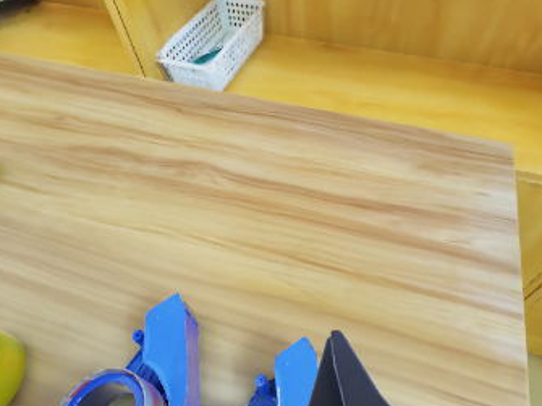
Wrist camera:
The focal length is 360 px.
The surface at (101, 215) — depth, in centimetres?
Depth: 52.4 cm.
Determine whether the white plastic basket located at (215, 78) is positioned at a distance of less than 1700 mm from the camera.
yes
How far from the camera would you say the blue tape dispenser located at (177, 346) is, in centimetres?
Roughly 34.0 cm from the viewpoint.
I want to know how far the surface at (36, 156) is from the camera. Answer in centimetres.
Close to 61.1 cm.
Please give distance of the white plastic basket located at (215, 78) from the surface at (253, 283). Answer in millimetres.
I get 440 mm.
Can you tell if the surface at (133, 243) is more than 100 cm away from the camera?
no
